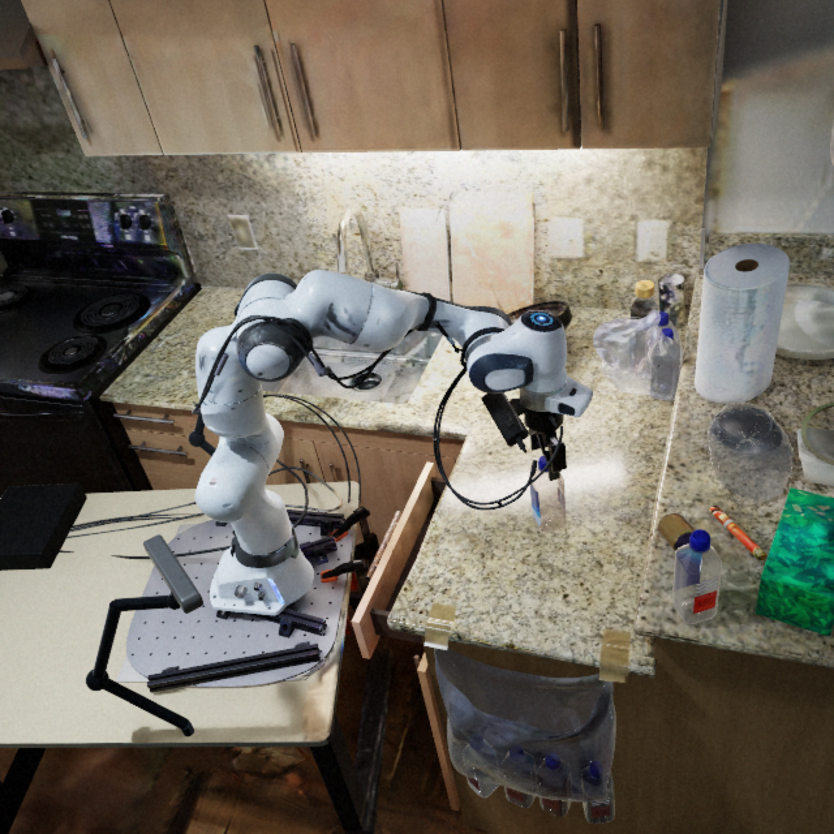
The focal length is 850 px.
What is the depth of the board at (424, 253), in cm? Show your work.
Physical span ≈ 13.7 cm
Opposite edges: (402, 255), (448, 252)
Span in the image = sqrt((448 - 402)^2 + (255 - 252)^2) = 46 px
Distance = focal length * physical span / span in the image = 850 * 13.7 / 46 = 253.2 cm
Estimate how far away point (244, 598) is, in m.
1.787
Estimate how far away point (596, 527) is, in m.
1.766
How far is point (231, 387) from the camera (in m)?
1.445
